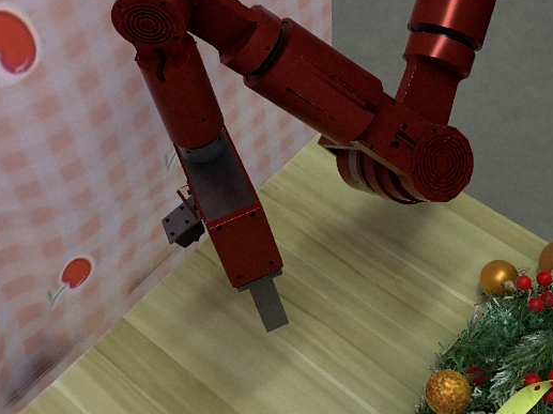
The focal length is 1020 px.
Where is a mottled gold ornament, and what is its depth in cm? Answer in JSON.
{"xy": [443, 396], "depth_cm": 85.0}
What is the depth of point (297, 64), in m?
0.729
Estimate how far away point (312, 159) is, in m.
1.129
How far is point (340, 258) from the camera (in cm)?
103.9
